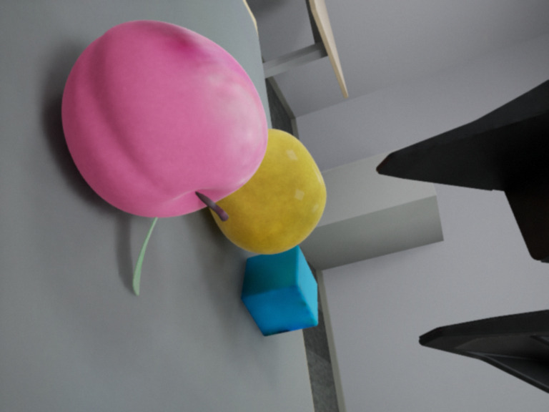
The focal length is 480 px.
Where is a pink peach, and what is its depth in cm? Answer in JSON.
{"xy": [159, 119], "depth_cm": 15.6}
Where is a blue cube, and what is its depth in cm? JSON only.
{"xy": [283, 282], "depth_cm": 30.2}
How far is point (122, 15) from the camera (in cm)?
25.8
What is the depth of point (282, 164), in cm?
26.7
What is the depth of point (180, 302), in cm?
23.4
